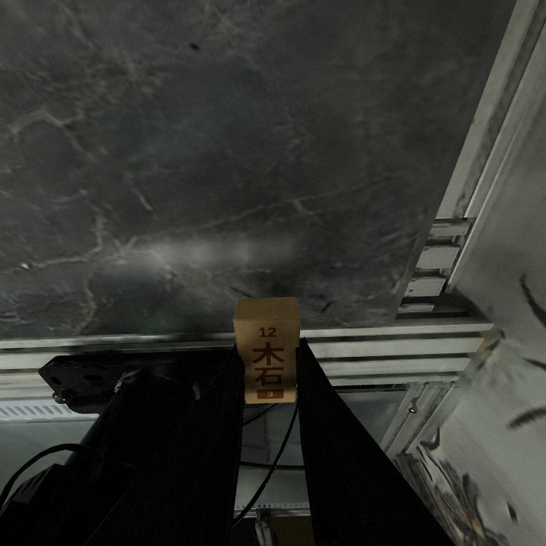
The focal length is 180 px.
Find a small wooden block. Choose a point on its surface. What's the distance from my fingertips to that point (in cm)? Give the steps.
Where the fingertips would meet: at (269, 354), depth ~ 9.7 cm
Small wooden block: at (256, 317), depth ~ 7.5 cm
Forward = object depth - fingertip depth = 7.5 - 9.7 = -2.2 cm
Right of the fingertips ~ -0.5 cm
Down from the fingertips ~ -2.4 cm
Straight-line distance = sqrt(forward**2 + right**2 + down**2) = sqrt((-2.2)**2 + (-0.5)**2 + (-2.4)**2) = 3.3 cm
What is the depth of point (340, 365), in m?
0.198
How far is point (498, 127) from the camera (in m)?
0.127
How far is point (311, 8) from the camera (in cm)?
8.4
